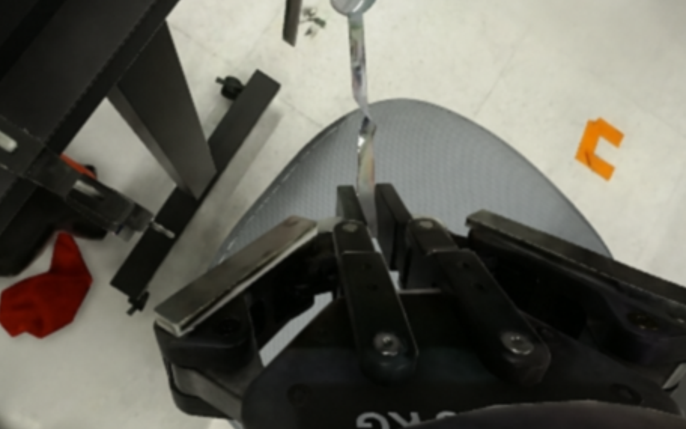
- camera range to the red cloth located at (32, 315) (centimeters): 75.7
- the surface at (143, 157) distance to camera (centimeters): 92.2
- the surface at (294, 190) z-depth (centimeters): 44.9
